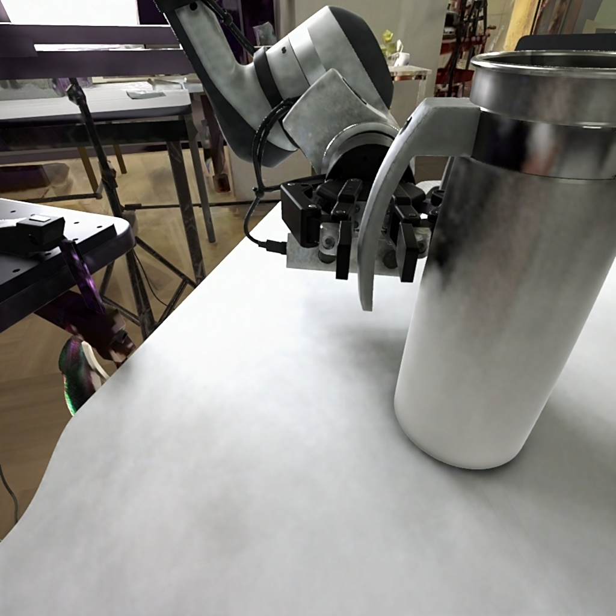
In camera coordinates, the steel jug seen at (482, 284) has a depth of 0.183 meters.
In camera coordinates, the spot at (598, 480) has a depth of 0.251 meters.
In camera coordinates, the spot at (391, 235) has a depth of 0.264 meters.
In camera coordinates, the spot at (373, 424) has a depth of 0.288 meters.
In camera coordinates, the spot at (274, 61) has a depth of 0.369 meters.
In camera coordinates, the spot at (355, 499) has a depth of 0.243 meters.
Relative to the camera, the spot at (177, 379) sits at a depth of 0.327 meters.
